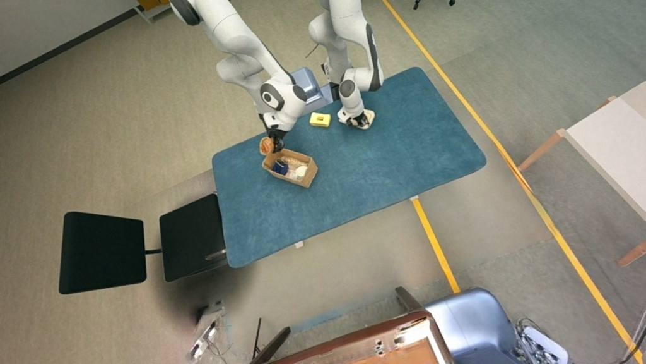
Find out if the cardboard box seen at (x=269, y=160) is farther than 0.9 m from the camera
Yes or no? Yes.
How far does the camera sit from pixel (x=327, y=281)? 1.71 m.
Pixel (x=374, y=314) closer than pixel (x=327, y=85)? Yes or no? Yes.
Which would the camera see as farther away: pixel (x=325, y=47) or pixel (x=337, y=284)? Pixel (x=337, y=284).
what is distance of pixel (x=345, y=92) to the camera 0.88 m.
Give me the depth of pixel (x=231, y=345). 1.70 m.
Straight-line distance, the cardboard box seen at (x=269, y=160) to pixel (x=337, y=284)? 1.16 m.
